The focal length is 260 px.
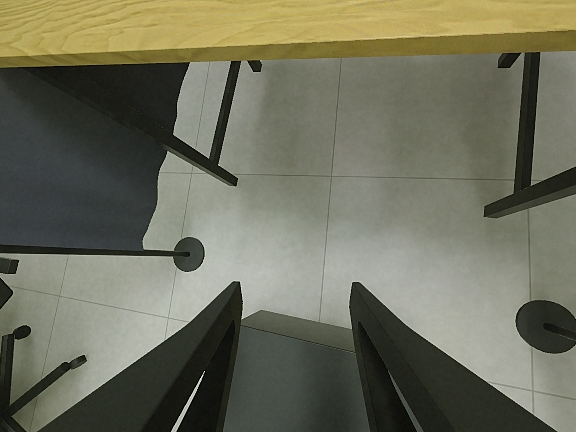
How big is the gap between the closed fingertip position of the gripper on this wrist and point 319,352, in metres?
0.62

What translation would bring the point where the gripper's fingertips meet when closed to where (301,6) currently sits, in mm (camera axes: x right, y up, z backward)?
(9, 217, -122)

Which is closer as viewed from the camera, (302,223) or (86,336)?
(302,223)

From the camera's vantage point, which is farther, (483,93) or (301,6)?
(483,93)

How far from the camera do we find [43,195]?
507 mm

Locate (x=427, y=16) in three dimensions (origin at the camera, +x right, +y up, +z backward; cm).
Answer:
(10.7, 15.2, -19.8)

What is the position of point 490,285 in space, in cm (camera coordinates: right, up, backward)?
(60.8, -20.8, -77.6)

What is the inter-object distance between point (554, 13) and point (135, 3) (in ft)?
1.24

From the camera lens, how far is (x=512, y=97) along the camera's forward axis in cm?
84.2

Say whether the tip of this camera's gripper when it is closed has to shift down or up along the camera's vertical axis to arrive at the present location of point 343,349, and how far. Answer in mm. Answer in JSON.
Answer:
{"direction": "down", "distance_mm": 291}

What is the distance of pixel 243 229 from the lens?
102.0cm

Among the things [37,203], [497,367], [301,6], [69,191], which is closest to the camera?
[301,6]

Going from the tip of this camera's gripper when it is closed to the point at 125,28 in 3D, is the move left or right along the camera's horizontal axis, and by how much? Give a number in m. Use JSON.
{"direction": "left", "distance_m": 0.181}

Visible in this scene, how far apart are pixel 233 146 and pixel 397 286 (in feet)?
2.69

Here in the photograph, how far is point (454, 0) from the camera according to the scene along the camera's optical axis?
0.20m

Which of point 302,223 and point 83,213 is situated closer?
point 83,213

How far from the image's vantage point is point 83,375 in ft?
3.63

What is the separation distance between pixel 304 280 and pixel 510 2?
839 mm

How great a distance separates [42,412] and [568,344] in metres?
1.93

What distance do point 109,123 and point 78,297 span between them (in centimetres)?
96.9

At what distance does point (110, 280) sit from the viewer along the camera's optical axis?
45.22 inches

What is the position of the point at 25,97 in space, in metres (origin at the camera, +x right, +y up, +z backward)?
(-0.466, 0.211, -0.468)

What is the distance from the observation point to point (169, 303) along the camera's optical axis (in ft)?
3.46

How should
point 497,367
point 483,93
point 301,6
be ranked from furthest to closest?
1. point 483,93
2. point 497,367
3. point 301,6

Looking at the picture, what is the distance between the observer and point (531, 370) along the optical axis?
2.357 ft

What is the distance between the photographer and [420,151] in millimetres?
891

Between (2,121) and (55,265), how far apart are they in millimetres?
1084
